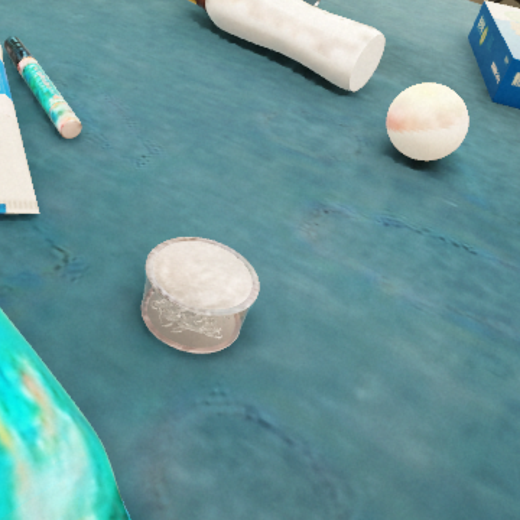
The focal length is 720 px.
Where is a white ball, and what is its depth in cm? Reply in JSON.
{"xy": [419, 135], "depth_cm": 56.1}
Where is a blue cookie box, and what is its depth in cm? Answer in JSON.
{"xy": [519, 77], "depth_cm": 71.5}
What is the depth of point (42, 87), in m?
0.545
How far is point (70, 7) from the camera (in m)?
0.731
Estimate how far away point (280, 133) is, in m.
0.590
